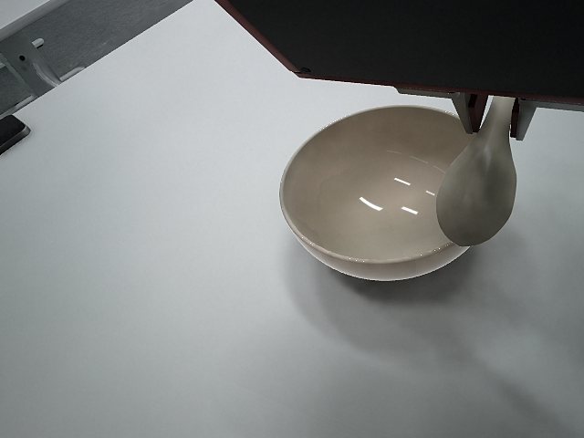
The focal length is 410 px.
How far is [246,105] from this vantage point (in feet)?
1.679

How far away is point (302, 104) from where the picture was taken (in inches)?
18.95

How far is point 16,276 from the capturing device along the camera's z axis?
427mm

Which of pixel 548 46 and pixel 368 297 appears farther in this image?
pixel 368 297

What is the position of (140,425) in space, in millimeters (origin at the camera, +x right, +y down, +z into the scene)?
(-107, 145, 291)

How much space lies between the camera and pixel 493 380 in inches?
9.84

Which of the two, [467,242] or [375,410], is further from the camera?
[375,410]

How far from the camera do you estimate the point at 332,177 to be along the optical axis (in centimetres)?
35.6

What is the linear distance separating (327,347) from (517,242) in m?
0.158

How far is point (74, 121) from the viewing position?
608 millimetres

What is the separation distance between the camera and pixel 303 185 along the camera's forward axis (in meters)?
0.339

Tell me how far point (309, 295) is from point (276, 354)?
0.051m

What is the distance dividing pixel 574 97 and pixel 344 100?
0.344m

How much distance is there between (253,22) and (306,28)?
2.0 centimetres

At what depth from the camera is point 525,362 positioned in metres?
0.251

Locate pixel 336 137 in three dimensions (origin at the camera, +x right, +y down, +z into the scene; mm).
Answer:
(37, -69, 348)

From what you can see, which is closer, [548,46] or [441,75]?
[548,46]
